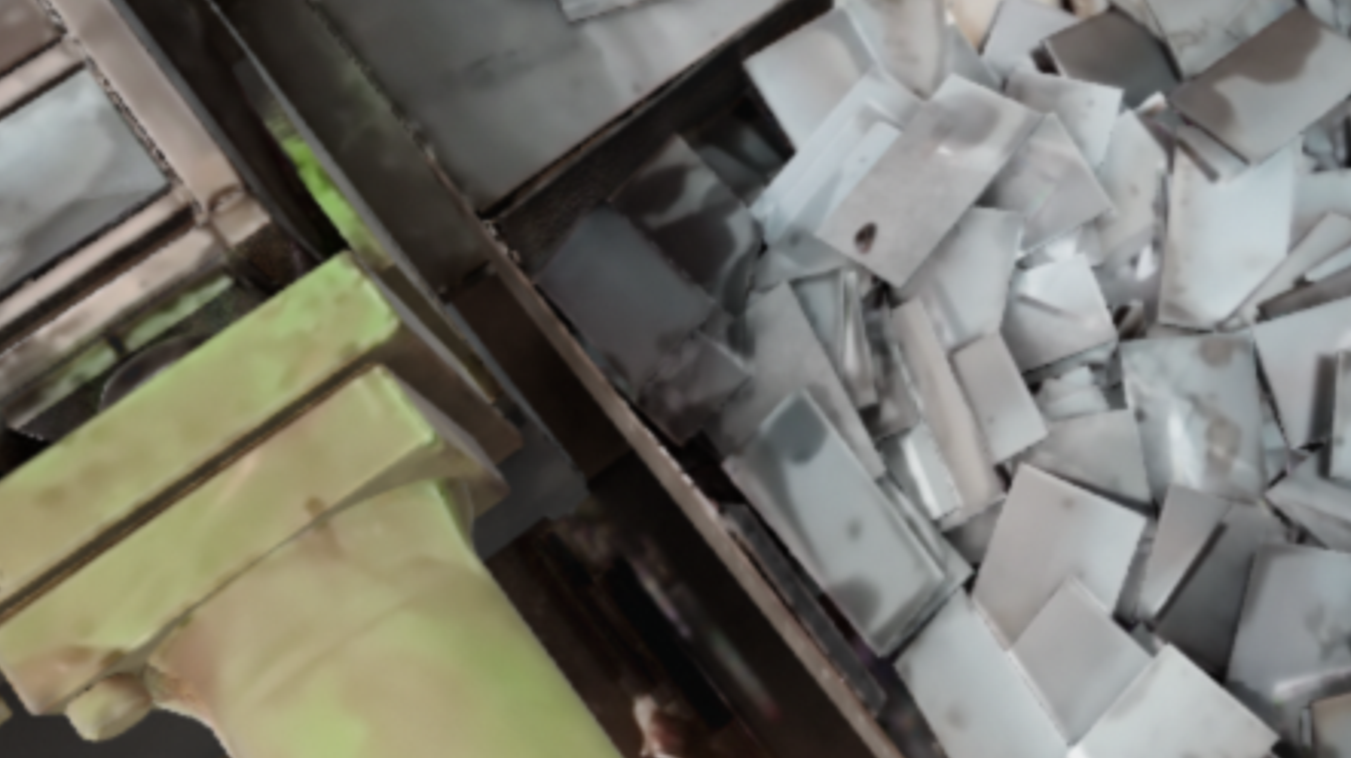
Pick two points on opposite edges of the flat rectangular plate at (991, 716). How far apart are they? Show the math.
Real span ≈ 5.0 cm
Endpoints: (941, 746), (1032, 692)
Span in pixels = √((1032 - 941)² + (746 - 692)²) = 106 px
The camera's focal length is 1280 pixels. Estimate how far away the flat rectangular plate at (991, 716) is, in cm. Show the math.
Distance = focal length × real span / span in pixels = 1280 × 5.0 / 106 = 60.4 cm
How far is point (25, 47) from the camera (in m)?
0.51
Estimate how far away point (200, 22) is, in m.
0.60
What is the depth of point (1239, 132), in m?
0.68
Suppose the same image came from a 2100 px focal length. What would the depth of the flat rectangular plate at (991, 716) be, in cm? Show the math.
Distance = focal length × real span / span in pixels = 2100 × 5.0 / 106 = 99.1 cm
